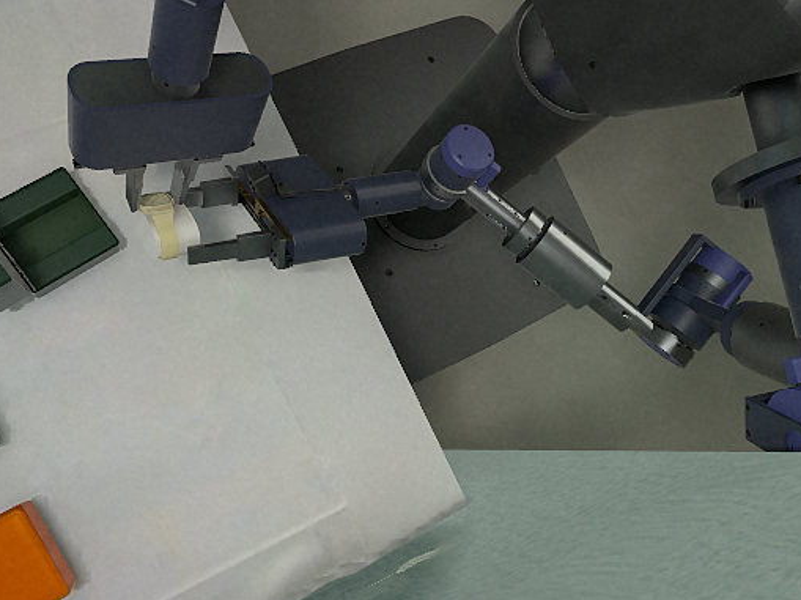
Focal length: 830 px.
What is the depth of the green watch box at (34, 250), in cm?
86.1
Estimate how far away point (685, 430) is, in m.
2.063
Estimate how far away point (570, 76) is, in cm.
79.6
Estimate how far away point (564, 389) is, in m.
1.957
